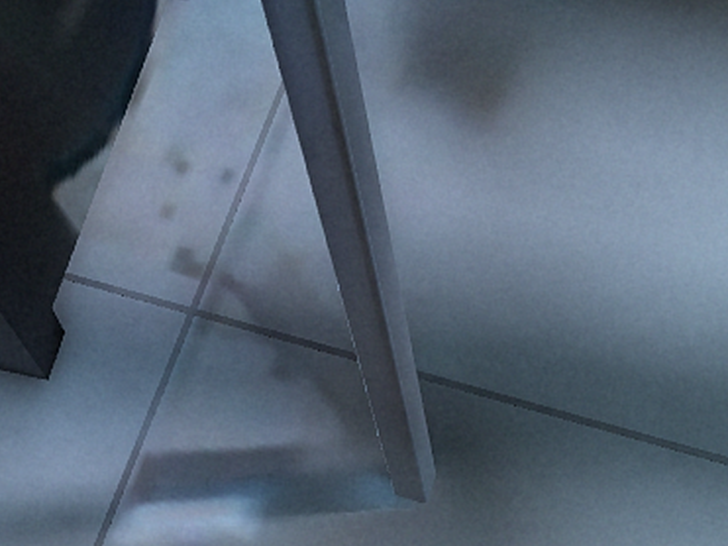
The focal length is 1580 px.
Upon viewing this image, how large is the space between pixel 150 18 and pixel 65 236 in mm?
174

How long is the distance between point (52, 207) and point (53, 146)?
3.9cm

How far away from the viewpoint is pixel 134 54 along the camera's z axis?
1077 mm

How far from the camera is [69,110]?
1000 millimetres

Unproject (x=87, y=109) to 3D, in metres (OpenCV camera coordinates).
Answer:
(-0.180, -0.107, 1.023)

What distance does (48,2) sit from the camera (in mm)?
954

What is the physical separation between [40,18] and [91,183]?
136mm

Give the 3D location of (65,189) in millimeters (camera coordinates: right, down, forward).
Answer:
(-192, -54, 1012)

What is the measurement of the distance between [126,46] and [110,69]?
2.6cm

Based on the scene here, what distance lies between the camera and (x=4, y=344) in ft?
3.24

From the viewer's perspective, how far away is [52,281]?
3.324ft

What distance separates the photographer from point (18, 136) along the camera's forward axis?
943 millimetres

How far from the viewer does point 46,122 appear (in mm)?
973

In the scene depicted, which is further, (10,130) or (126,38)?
(126,38)

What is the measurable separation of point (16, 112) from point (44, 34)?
0.05 metres

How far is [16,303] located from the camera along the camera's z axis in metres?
0.97

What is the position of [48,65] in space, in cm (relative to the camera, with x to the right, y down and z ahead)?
(-19.3, -12.7, 96.4)

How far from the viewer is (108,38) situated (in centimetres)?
103.7

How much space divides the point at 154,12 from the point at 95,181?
0.13 m
